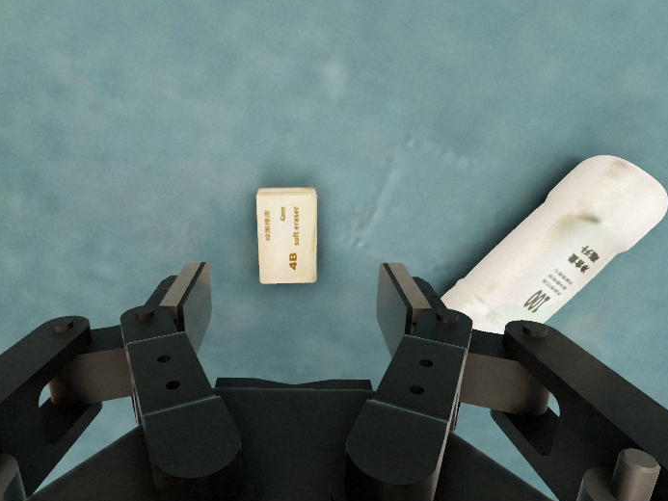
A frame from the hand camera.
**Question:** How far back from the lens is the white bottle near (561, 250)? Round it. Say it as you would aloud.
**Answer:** Twenty centimetres.

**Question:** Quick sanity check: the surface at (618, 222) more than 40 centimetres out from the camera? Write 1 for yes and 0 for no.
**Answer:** 0

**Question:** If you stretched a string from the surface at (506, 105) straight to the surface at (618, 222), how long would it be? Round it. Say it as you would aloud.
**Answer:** Six centimetres.

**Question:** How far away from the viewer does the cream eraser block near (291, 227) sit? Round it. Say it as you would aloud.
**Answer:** Twenty-one centimetres.

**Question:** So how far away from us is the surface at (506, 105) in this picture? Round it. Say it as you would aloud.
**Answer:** Twenty-one centimetres.

